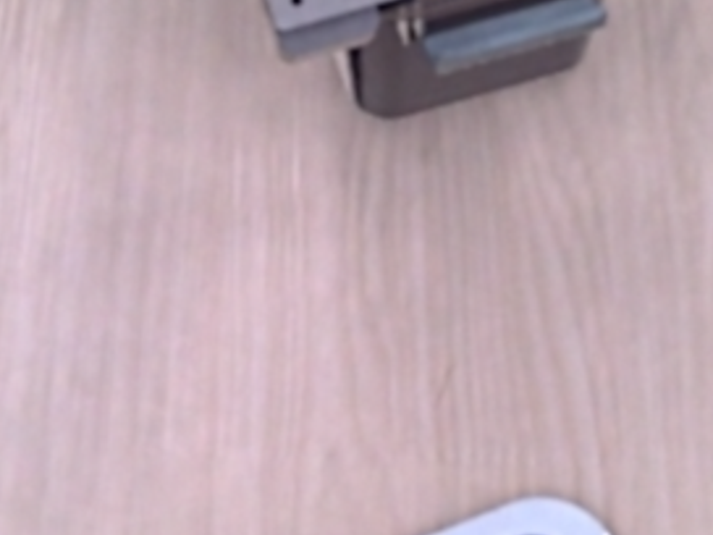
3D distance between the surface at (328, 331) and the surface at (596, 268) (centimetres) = 13.4
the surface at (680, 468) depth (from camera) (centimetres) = 86.6
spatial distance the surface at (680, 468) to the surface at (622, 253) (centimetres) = 11.3
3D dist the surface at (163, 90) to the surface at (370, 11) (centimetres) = 24.9
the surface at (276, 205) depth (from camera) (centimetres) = 93.3
